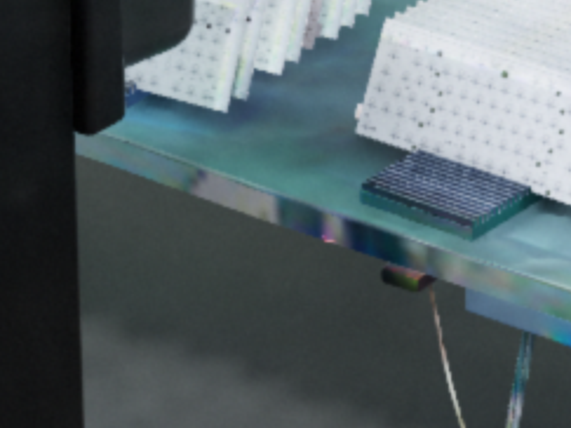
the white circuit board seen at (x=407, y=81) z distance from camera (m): 4.28
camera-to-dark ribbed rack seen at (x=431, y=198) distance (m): 4.16
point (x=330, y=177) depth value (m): 4.25
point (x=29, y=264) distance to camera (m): 3.92
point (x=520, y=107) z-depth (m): 4.19
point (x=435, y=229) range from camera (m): 4.15
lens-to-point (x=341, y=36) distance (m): 4.57
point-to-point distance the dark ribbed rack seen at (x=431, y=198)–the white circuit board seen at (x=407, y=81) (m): 0.17
